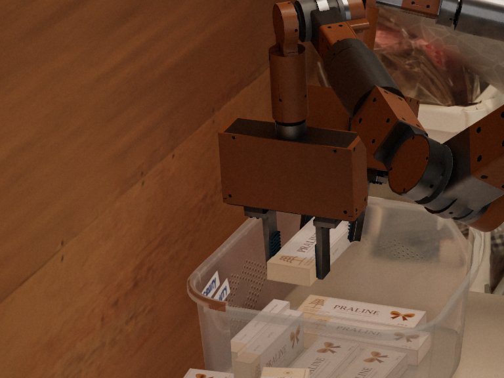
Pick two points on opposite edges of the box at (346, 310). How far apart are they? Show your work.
True size ~ 15.7 cm
Edge pixels: (300, 305), (426, 319)
Apparent size = sqrt((426 - 300)**2 + (319 - 305)**2) = 127 px
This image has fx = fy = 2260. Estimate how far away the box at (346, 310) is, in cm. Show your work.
Distance = focal length * true size / apparent size = 2260 * 15.7 / 127 = 279.4 cm
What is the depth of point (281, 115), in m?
2.454
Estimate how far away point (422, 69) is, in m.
2.860
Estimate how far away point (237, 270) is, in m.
2.705
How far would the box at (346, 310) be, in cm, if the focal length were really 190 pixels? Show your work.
Distance = focal length * true size / apparent size = 190 * 15.7 / 127 = 23.5 cm
